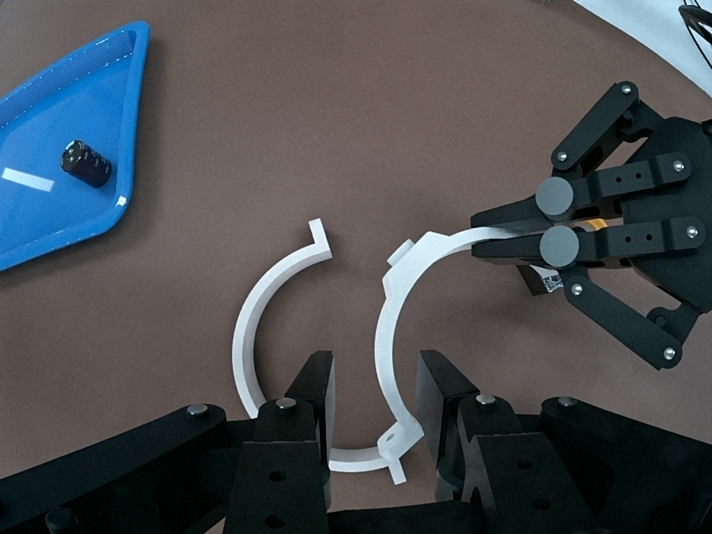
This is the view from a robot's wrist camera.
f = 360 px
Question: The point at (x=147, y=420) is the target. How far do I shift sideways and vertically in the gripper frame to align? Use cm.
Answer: left by 18.3 centimetres / down by 10.1 centimetres

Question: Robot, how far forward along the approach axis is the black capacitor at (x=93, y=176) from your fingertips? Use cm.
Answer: about 14.8 centimetres

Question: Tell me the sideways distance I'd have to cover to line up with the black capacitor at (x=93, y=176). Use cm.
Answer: left by 24.7 centimetres

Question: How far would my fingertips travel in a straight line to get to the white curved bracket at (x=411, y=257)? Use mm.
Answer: about 64 millimetres

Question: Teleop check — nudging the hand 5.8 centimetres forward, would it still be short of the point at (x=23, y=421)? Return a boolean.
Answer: true

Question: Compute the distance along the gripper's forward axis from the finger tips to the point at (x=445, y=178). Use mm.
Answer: about 171 millimetres

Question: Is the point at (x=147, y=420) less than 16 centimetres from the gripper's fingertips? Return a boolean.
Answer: false

